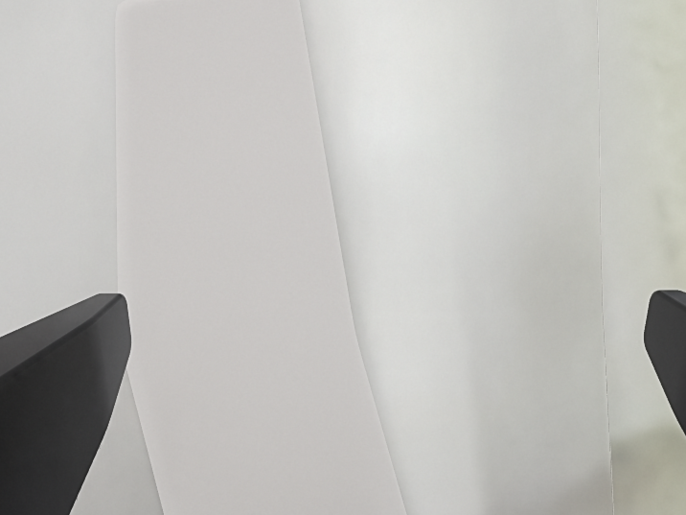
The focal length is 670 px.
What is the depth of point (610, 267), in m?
0.223
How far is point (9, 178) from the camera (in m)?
0.222
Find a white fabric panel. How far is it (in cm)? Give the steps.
Pixel: (204, 291)
Edge pixels: (127, 372), (353, 321)
Apparent size = √((353 − 127)² + (372 − 321)²) = 232 px
Actual size ≈ 7.2 cm
Depth = focal length × actual size / apparent size = 670 × 7.2 / 232 = 20.8 cm
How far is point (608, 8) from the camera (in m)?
0.245
